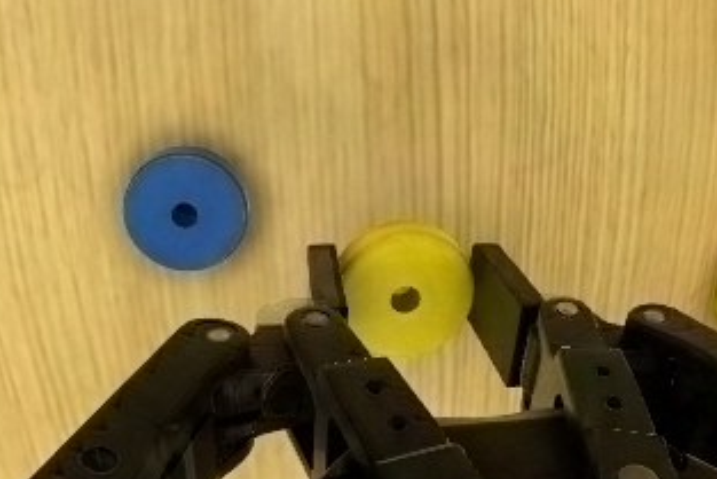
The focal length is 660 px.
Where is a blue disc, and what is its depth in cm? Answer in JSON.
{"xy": [211, 218], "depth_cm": 19.1}
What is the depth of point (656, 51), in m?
0.20
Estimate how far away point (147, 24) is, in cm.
18.3
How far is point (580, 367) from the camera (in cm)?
9.9
